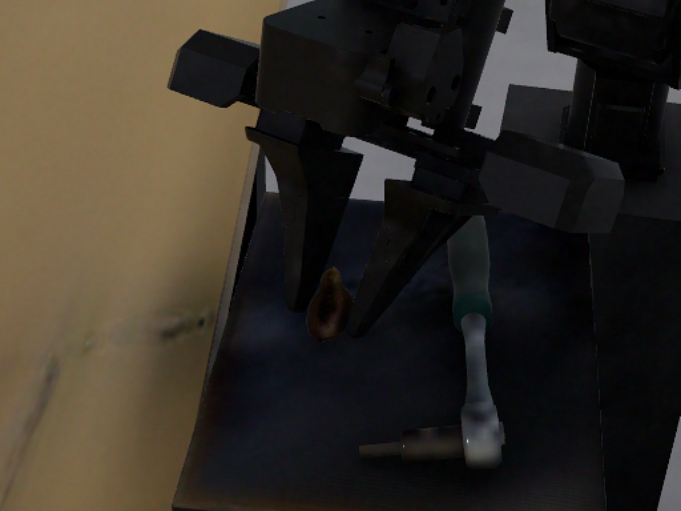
Question: Guess how far pixel x=345, y=333 is from the lens. Use cm.
Answer: About 54.6 centimetres.

Question: How far from the camera would you say the ratchet wrench at x=478, y=437 is in cm?
Answer: About 46.7 centimetres.

Question: If you measured straight from pixel x=371, y=24 to the ratchet wrench at x=478, y=437 with a ruler, what would you get in cm?
Answer: About 15.5 centimetres.

Question: Between pixel x=311, y=253 and pixel x=345, y=333, what's the distance in cm?
Answer: About 3.9 centimetres.

Question: Which sits in front relative to the camera, pixel x=420, y=248 or pixel x=617, y=351?
Answer: Pixel x=420, y=248.

Question: How far away from the viewer does pixel x=311, y=253 sit in cm?
Answer: About 53.4 centimetres.

Question: Now find how far pixel x=252, y=88 is from pixel x=460, y=149. Use cm.
Answer: About 10.3 centimetres.

